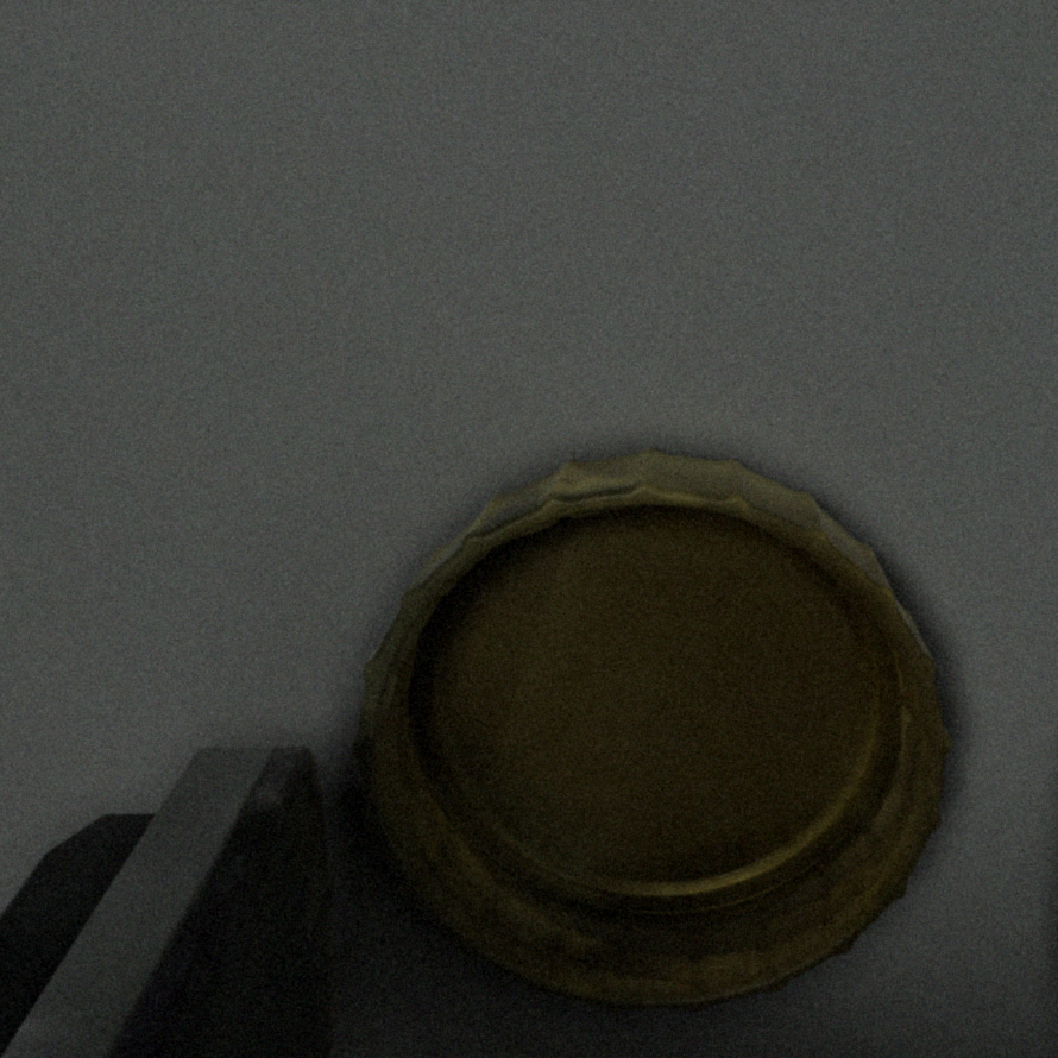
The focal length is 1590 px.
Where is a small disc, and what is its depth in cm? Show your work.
Position in the image: (707, 668)
Edge pixels: (395, 875), (897, 601)
Size in pixels = sqrt((897 - 395)^2 + (875 - 601)^2) = 572 px
Actual size ≈ 4.0 cm
Distance = focal length * actual size / size in pixels = 1590 * 4.0 / 572 = 11.1 cm
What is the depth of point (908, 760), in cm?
11.4
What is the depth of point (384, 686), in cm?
10.8
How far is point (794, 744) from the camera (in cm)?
12.0
